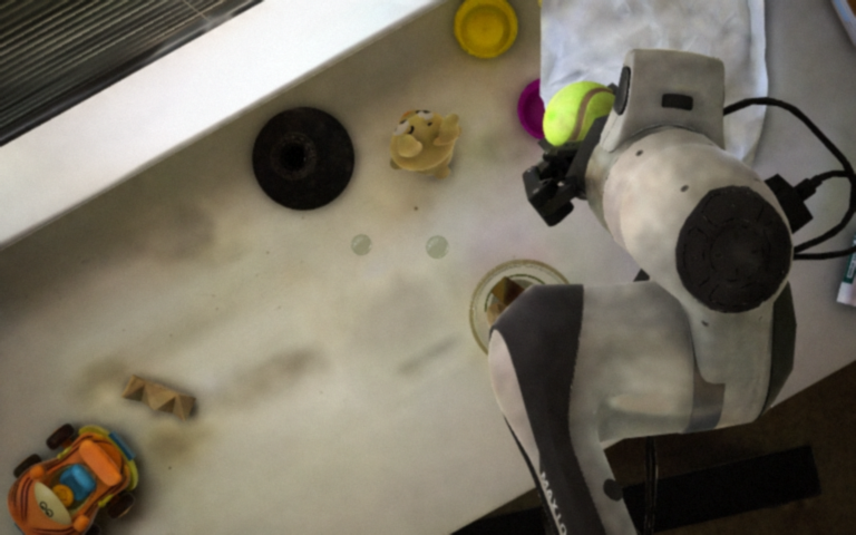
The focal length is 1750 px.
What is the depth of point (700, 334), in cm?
103.1
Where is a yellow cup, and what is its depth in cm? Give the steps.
Pixel: (492, 22)
Opposite edges: (453, 28), (516, 28)
Apparent size = 516 - 453 = 63 px
True size ≈ 6.1 cm
Depth = focal length · true size / apparent size = 1750 · 6.1 / 63 = 169.4 cm
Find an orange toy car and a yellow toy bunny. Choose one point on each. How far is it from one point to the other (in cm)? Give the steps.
Orange toy car: pixel (59, 495), depth ≈ 160.6 cm
Yellow toy bunny: pixel (410, 151), depth ≈ 152.7 cm
Difference in the image plane ≈ 44.8 cm
Depth difference = 160.6 - 152.7 = 7.9 cm
Total distance = √(difference in the image plane² + depth difference²) = √(44.8² + 7.9²) = 45.5 cm
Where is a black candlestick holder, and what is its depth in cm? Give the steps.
Pixel: (311, 174)
Opposite edges: (251, 158), (354, 158)
Apparent size = 354 - 251 = 103 px
True size ≈ 9.6 cm
Depth = focal length · true size / apparent size = 1750 · 9.6 / 103 = 163.1 cm
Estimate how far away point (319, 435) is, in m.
1.654
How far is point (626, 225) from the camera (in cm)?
105.6
